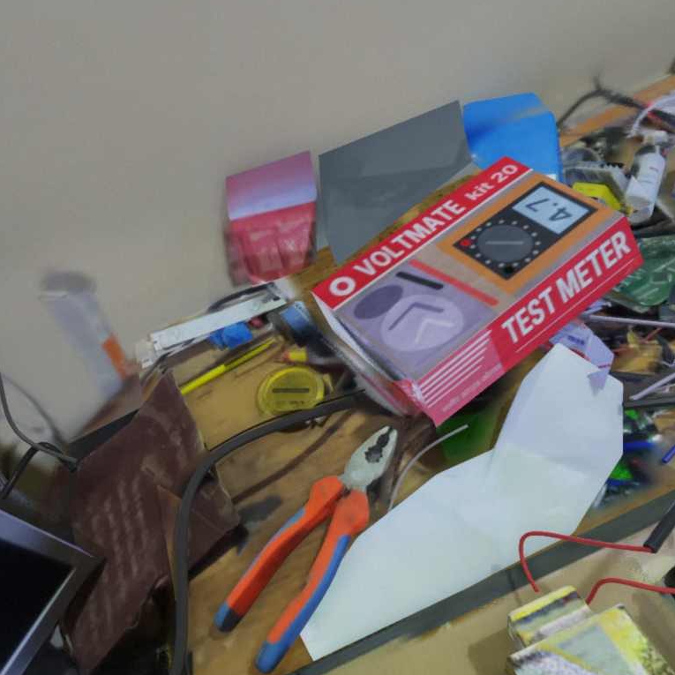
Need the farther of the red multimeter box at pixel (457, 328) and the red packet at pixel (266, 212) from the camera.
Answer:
red packet
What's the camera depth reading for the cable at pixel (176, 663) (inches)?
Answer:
14
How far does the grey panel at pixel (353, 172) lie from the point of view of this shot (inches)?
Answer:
20
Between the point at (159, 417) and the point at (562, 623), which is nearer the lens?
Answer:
point at (562, 623)
